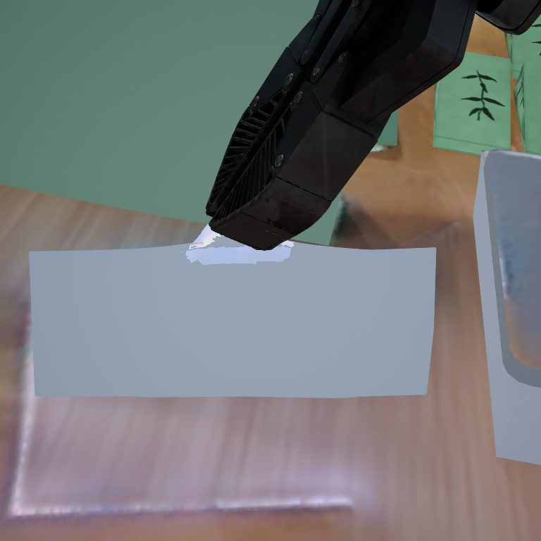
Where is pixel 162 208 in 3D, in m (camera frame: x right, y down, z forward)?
(-0.064, -0.037, 0.448)

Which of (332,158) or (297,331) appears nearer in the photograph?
(332,158)

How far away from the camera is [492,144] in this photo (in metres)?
0.562

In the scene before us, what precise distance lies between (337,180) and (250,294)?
0.074 meters

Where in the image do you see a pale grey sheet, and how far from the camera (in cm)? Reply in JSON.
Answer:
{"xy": [158, 331], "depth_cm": 31.6}

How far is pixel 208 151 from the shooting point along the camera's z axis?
419 mm

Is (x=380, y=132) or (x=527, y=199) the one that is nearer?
(x=380, y=132)

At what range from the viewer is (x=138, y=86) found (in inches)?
15.85

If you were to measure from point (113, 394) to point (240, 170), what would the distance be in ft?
0.356

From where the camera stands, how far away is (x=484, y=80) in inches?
24.12

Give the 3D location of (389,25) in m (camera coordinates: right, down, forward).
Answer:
(0.040, -0.082, 0.253)

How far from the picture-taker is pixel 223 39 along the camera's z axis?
0.379 meters

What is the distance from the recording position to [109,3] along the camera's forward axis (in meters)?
0.378

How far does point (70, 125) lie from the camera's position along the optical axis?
1.393 feet

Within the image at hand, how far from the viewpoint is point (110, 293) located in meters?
0.306

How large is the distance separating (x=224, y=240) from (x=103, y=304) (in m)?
0.056

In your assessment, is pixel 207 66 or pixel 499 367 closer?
pixel 499 367

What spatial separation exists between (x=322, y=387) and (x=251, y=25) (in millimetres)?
180
